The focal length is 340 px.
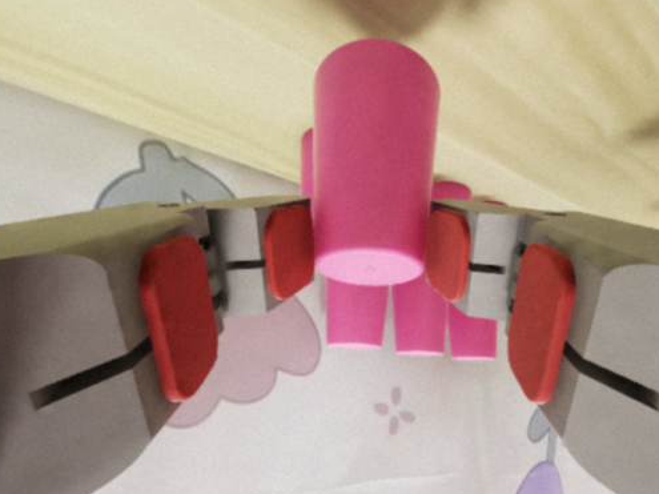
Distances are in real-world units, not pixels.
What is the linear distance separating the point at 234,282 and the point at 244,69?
19.4 cm

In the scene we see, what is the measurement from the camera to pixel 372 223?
116 mm

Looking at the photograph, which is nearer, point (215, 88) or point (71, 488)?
point (71, 488)

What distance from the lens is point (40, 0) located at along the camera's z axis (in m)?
0.240

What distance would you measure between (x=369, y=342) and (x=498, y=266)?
6.08 inches

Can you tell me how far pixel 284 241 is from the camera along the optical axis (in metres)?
0.117

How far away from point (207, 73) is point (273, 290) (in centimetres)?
20.7

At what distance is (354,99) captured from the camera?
0.134 meters

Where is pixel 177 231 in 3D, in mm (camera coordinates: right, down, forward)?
(-28, -2, 74)

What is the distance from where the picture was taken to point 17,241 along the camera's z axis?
0.056 meters

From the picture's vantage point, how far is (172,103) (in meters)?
0.295

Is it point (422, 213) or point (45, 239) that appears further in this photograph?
point (422, 213)

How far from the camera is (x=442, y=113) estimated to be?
25.7cm

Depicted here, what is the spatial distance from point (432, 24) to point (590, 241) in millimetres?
198

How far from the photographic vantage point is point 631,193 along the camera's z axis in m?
0.303

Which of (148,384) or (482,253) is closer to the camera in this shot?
(148,384)

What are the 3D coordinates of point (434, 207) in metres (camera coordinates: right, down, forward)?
(0.043, -0.014, 0.128)

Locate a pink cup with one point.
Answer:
(386, 80)
